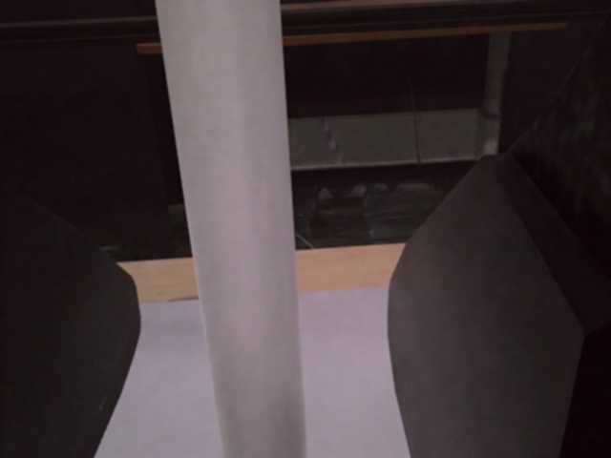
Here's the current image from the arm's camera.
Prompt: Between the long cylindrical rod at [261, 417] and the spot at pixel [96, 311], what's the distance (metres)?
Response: Around 0.064 meters

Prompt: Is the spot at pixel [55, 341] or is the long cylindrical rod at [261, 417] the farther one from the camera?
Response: The long cylindrical rod at [261, 417]

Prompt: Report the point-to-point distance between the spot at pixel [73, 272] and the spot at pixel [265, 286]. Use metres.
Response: Around 0.052 meters

